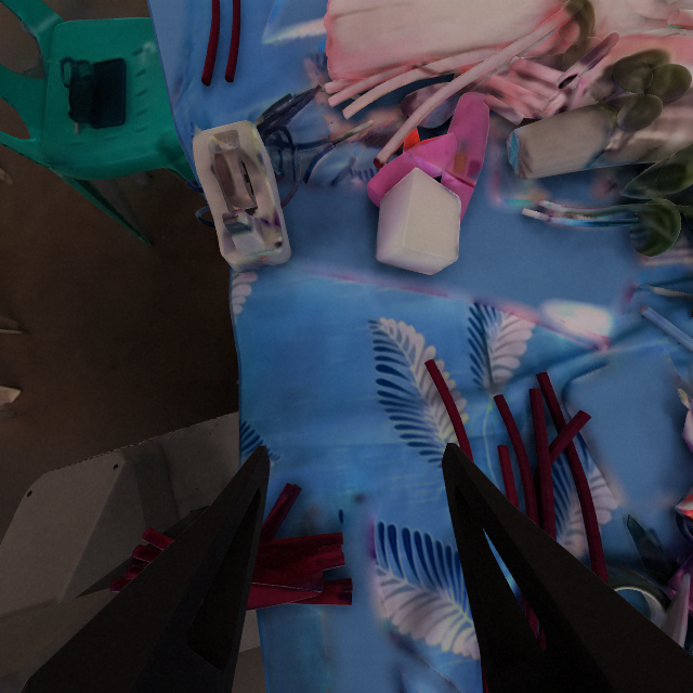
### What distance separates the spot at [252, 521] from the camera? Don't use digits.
one hundred seven millimetres

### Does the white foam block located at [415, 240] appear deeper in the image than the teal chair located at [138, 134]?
nope

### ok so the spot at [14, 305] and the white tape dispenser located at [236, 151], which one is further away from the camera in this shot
the spot at [14, 305]

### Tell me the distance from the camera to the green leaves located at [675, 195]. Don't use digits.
two hundred thirty-one millimetres

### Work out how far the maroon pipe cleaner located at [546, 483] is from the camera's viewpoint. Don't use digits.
two hundred four millimetres

